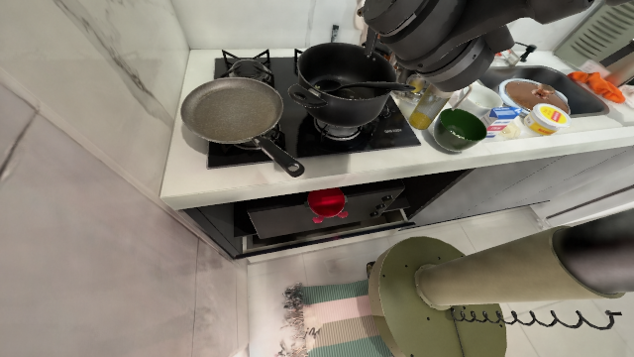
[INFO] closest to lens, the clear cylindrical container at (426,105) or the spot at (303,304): The clear cylindrical container at (426,105).
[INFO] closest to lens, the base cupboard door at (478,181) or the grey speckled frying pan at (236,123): The grey speckled frying pan.
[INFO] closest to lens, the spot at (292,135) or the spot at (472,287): The spot at (292,135).
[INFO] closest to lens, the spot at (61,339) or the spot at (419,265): The spot at (61,339).
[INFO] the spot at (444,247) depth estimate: 42.5 inches.
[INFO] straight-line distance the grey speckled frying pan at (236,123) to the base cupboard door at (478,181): 34.3 inches.
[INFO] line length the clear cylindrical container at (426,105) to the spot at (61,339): 29.5 inches.
